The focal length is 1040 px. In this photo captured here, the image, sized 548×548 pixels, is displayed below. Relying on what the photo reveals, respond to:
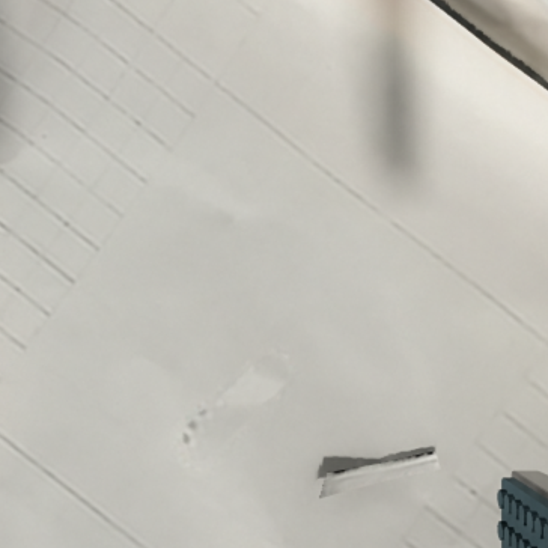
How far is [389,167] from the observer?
0.245 meters

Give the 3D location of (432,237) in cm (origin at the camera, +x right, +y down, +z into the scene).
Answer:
(3.7, -0.9, 24.6)

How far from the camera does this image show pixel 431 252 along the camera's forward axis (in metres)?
0.247

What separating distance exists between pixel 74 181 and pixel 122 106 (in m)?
0.021

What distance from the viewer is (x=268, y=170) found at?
247 mm

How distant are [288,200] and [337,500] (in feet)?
0.239

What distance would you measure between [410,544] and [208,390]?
0.061m

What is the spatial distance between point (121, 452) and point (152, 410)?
0.50 inches

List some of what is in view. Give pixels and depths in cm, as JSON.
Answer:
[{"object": "small paper strip", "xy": [414, 462], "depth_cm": 25.0}]

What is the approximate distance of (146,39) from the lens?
0.245 metres

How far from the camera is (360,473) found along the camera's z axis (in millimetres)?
250

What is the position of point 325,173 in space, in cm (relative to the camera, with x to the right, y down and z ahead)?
(1.2, -2.4, 24.6)

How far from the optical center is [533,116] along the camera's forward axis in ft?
0.789

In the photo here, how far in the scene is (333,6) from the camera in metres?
0.241

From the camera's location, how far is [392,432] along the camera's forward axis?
0.825 ft
